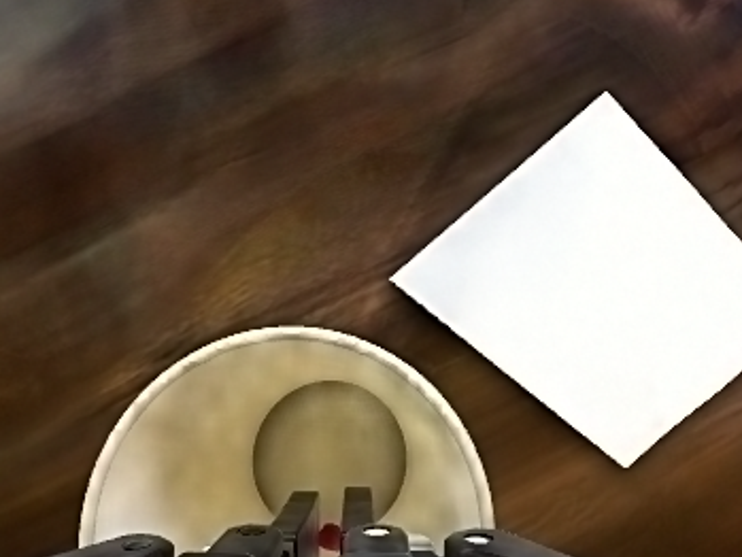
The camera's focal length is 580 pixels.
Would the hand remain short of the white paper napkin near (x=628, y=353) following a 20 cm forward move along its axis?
No
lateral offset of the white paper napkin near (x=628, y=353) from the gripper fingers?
Right 0.113 m
